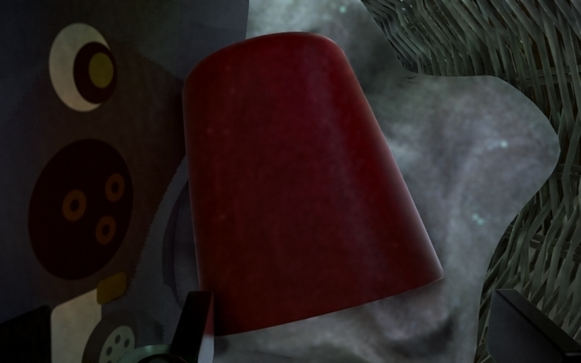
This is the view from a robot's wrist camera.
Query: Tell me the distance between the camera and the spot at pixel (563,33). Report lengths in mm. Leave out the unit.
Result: 162
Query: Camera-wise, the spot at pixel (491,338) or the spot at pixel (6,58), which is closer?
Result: spot at pixel (6,58)
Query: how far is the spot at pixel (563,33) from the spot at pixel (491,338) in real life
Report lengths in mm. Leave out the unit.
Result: 100
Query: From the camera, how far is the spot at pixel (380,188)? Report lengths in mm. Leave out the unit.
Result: 152
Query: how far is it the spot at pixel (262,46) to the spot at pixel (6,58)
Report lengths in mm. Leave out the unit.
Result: 72
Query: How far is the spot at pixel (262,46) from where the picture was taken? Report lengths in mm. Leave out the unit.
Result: 160
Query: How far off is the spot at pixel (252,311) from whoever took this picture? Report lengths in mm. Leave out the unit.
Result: 140
